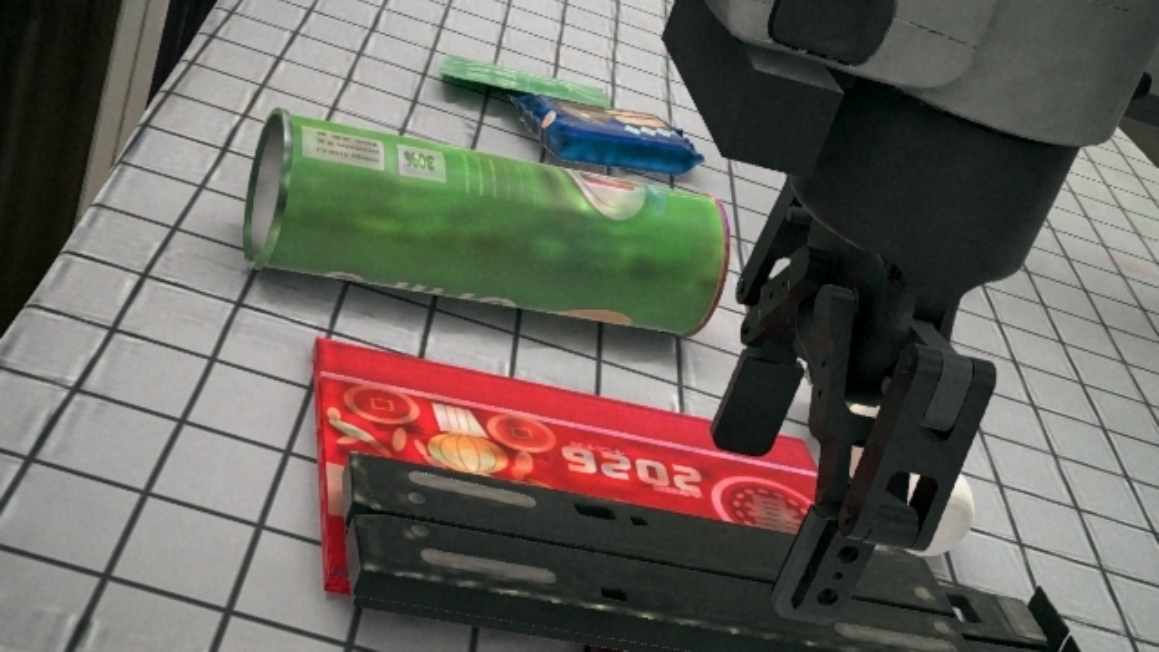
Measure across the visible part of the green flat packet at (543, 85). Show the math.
True size ≈ 9.7 cm
Edges: (442, 63), (606, 100)
Size in pixels = sqrt((606 - 442)^2 + (100 - 63)^2) = 168 px
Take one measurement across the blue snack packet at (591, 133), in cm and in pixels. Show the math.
True size ≈ 9.8 cm
Edges: (525, 122), (696, 152)
Size in pixels = sqrt((696 - 525)^2 + (152 - 122)^2) = 174 px
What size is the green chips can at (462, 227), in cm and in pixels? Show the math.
True size ≈ 20.9 cm
Edges: (248, 184), (726, 280)
Size in pixels = sqrt((726 - 248)^2 + (280 - 184)^2) = 488 px
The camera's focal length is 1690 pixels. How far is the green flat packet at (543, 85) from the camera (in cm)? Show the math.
Distance = focal length * true size / size in pixels = 1690 * 9.7 / 168 = 97.6 cm
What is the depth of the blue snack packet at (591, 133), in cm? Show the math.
Distance = focal length * true size / size in pixels = 1690 * 9.8 / 174 = 95.2 cm
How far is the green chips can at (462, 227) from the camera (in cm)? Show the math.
Distance = focal length * true size / size in pixels = 1690 * 20.9 / 488 = 72.4 cm
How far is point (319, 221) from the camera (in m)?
0.674
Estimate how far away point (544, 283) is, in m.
0.717
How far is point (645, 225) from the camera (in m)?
0.727
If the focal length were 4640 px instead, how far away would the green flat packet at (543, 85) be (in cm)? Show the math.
Distance = focal length * true size / size in pixels = 4640 * 9.7 / 168 = 267.9 cm
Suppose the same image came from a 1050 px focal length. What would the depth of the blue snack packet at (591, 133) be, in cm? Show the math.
Distance = focal length * true size / size in pixels = 1050 * 9.8 / 174 = 59.1 cm
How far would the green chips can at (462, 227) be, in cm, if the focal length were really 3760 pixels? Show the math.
Distance = focal length * true size / size in pixels = 3760 * 20.9 / 488 = 161.0 cm
